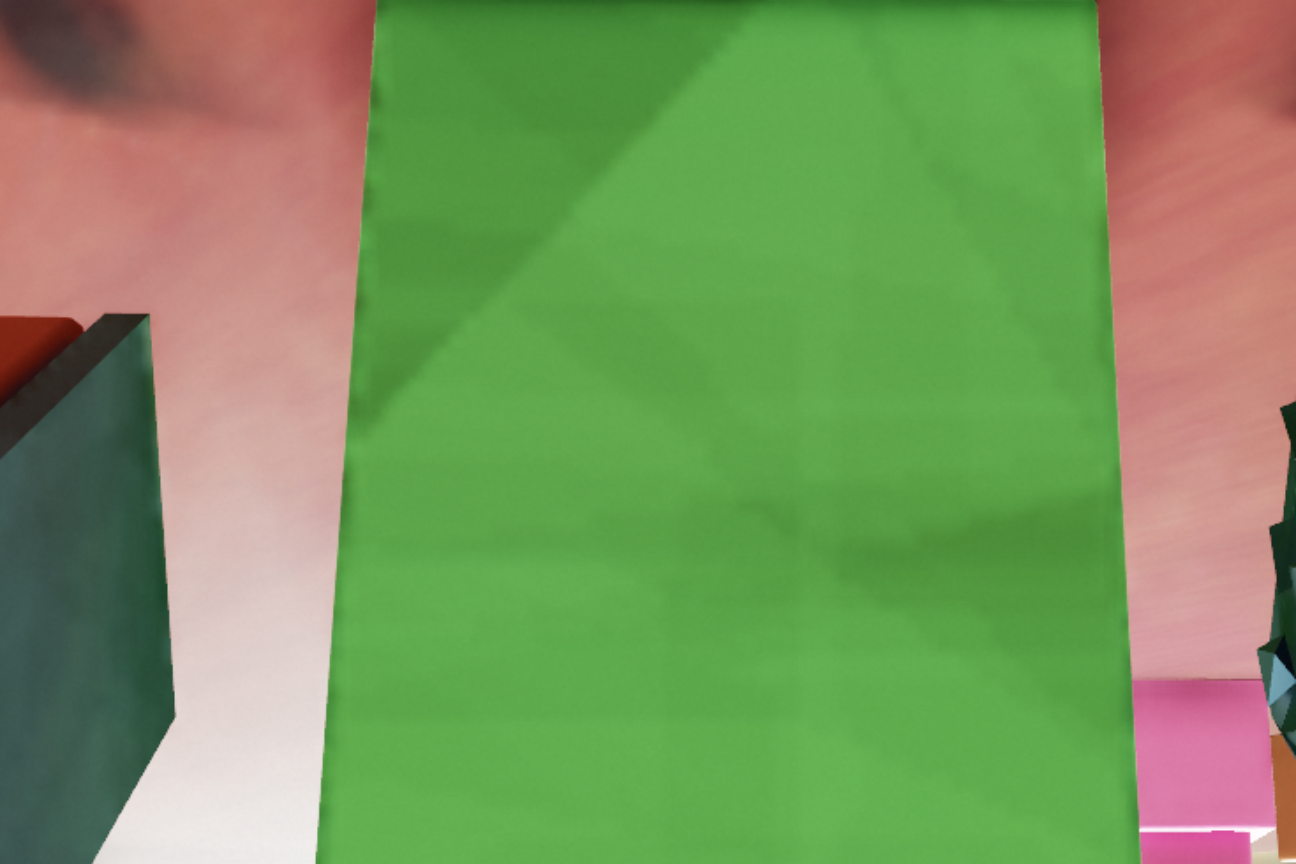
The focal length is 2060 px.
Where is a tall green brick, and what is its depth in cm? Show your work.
Pixel: (856, 362)
Opposite edges: (340, 504), (1122, 507)
Span in pixels = sqrt((1122 - 340)^2 + (507 - 504)^2) = 782 px
Real span: about 3.1 cm
Distance from the camera = focal length * real span / span in pixels = 2060 * 3.1 / 782 = 8.2 cm
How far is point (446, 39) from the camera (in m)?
0.089
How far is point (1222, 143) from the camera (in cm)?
10.6
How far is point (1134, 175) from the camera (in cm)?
11.0
